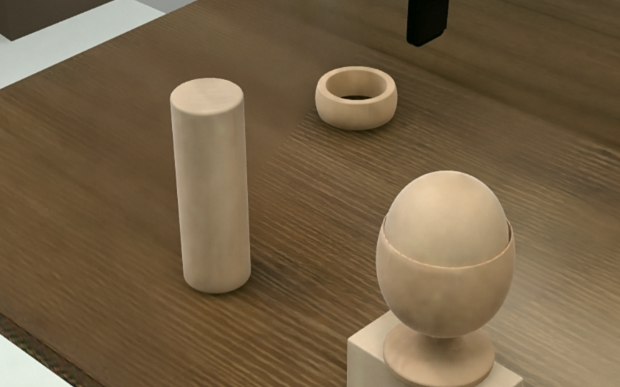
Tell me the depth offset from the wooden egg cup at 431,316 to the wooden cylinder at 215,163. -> approx. 8.1 cm
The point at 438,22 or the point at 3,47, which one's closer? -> the point at 438,22
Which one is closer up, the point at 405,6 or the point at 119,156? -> the point at 119,156
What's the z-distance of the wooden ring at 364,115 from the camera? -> approx. 67.0 cm
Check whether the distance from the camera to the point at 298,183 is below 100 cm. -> yes
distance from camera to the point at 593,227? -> approx. 60.6 cm
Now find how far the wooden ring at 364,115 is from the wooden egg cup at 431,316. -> approx. 23.8 cm
